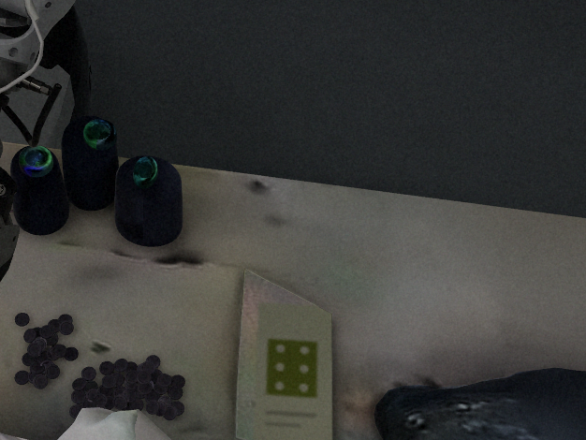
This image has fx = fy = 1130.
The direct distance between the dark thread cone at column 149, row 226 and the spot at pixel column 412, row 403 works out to 31.5 centimetres.
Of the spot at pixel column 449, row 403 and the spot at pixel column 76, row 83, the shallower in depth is the spot at pixel column 449, row 403.
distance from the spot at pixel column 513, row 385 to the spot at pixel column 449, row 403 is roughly 7.1 centimetres
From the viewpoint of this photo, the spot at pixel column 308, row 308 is 115.4 centimetres away.
